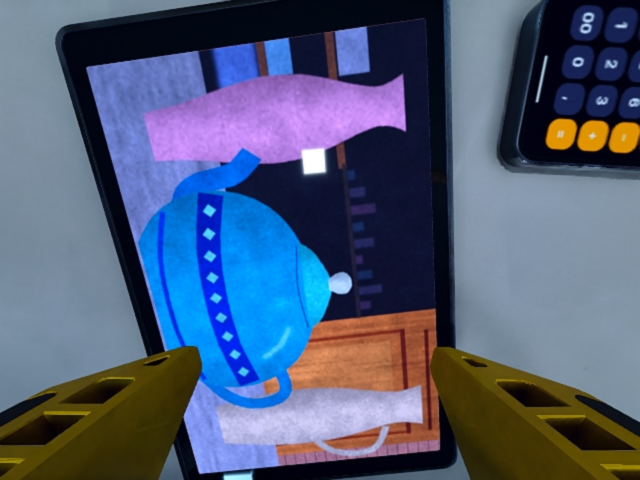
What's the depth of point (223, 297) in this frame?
Its depth is about 11.0cm.
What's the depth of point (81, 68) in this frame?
Its depth is about 9.2cm.
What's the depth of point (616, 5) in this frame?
Its depth is about 9.1cm.
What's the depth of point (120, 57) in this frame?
Its depth is about 9.1cm.
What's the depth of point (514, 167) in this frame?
Its depth is about 11.3cm.
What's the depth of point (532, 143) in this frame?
Its depth is about 10.1cm.
